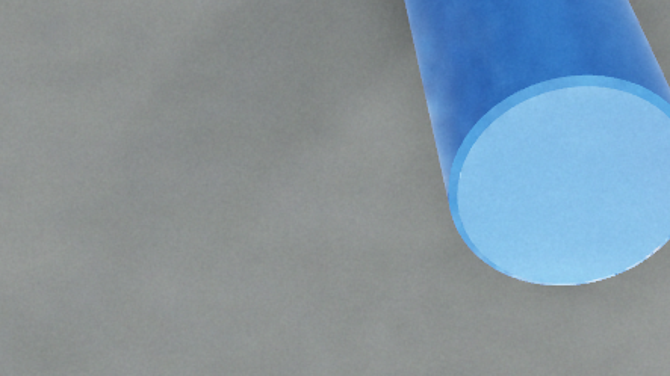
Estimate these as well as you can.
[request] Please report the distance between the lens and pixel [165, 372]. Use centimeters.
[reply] 18.4 centimeters
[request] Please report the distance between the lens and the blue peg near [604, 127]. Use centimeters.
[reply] 11.1 centimeters
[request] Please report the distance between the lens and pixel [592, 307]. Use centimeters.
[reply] 18.3 centimeters
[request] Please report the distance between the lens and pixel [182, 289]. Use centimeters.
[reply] 17.8 centimeters
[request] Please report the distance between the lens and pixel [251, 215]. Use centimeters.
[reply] 17.4 centimeters
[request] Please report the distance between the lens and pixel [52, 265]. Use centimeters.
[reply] 17.5 centimeters
